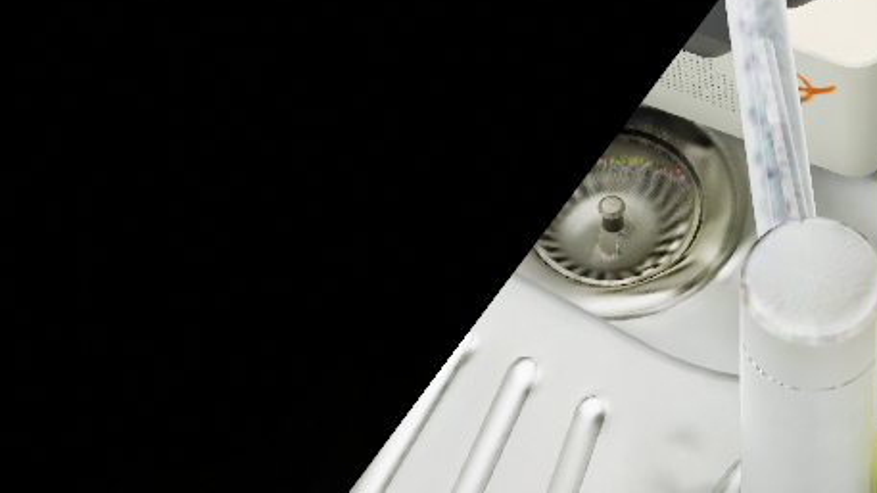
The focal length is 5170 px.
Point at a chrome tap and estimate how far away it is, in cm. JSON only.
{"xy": [778, 127], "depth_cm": 181.6}
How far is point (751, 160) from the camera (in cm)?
188.2
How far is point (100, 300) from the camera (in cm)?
94.2
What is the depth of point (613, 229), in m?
2.208
